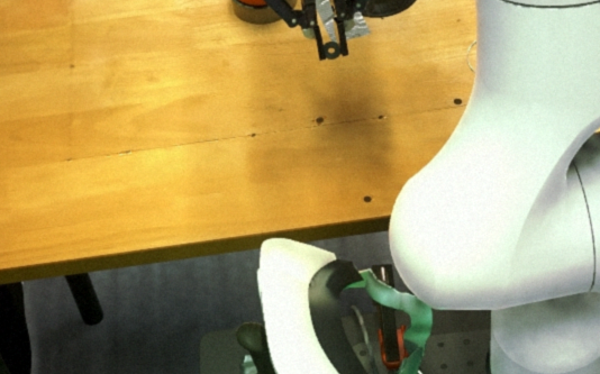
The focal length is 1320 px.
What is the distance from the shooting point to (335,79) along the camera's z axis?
155.4 centimetres

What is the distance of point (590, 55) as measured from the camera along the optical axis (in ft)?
2.616

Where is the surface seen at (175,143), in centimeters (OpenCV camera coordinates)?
(-14.2, -5.0, 151.5)

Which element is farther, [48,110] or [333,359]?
[48,110]

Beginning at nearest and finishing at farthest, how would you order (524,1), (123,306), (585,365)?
1. (524,1)
2. (585,365)
3. (123,306)

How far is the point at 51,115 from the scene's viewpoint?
1.564 meters

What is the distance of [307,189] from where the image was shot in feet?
4.762

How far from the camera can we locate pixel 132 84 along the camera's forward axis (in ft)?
5.192

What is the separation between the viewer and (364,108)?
4.986 feet

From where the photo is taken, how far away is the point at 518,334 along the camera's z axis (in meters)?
0.999

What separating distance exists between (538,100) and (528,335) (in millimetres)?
240

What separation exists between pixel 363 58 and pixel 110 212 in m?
0.355

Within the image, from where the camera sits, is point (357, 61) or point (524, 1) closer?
point (524, 1)

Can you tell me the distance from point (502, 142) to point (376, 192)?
23.37 inches

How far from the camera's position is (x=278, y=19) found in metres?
1.625

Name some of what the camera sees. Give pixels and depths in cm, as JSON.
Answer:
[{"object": "white headset", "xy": [303, 297], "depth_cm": 111.9}]

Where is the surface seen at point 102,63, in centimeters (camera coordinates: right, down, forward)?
(-24.0, -15.1, 161.1)

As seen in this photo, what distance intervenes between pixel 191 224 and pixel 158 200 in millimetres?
53
